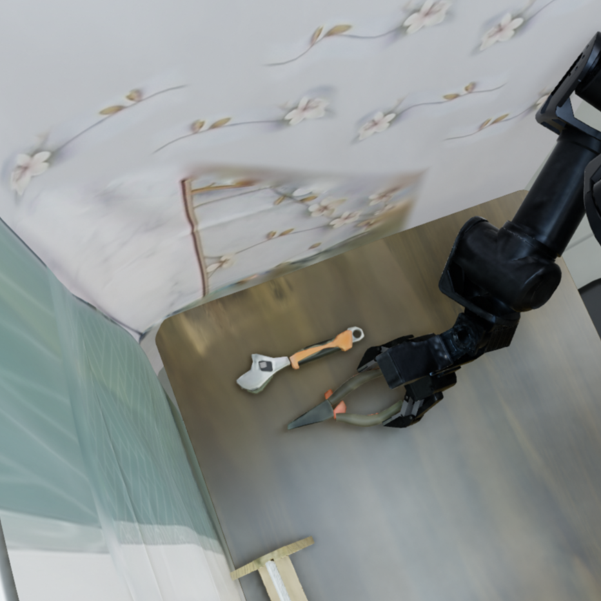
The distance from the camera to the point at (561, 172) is 115.8 centimeters.
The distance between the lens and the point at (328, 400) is 136.0 centimeters.
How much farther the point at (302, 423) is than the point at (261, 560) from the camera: 20.0 centimeters.
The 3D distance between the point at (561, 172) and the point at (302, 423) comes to 49.6 centimeters.
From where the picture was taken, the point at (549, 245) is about 115.5 centimeters away.
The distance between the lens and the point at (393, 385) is 118.7 centimeters.
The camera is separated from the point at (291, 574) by 131.9 centimeters.
